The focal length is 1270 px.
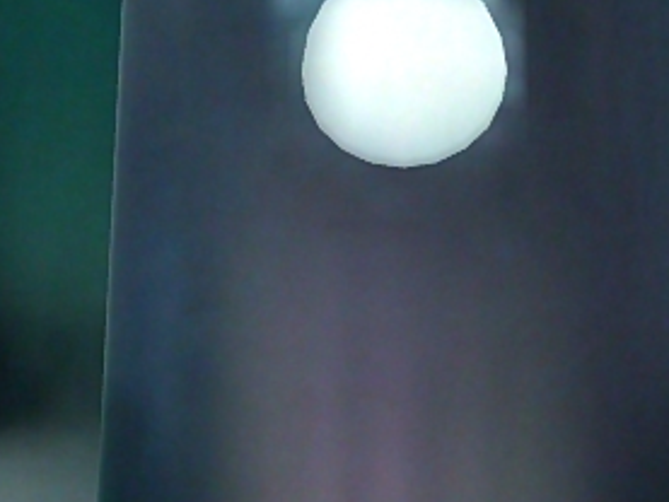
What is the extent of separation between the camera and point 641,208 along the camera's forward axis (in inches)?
3.29

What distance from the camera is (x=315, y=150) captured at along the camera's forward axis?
0.264 ft

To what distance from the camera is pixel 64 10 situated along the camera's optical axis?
0.466 feet

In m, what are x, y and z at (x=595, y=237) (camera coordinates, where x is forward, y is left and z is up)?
(0.081, -0.017, 0.001)

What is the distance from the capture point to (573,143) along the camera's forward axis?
81mm

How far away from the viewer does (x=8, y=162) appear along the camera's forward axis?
0.14 m

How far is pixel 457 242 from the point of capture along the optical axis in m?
0.08

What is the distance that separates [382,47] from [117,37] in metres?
0.07

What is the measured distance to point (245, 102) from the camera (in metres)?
0.08

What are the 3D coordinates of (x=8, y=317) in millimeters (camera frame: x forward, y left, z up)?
(138, 34, -7)

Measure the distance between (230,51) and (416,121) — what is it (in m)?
0.01

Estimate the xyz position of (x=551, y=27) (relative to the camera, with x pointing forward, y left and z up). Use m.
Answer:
(0.082, -0.014, 0.015)

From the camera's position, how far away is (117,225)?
0.09 m

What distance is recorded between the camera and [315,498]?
0.08m
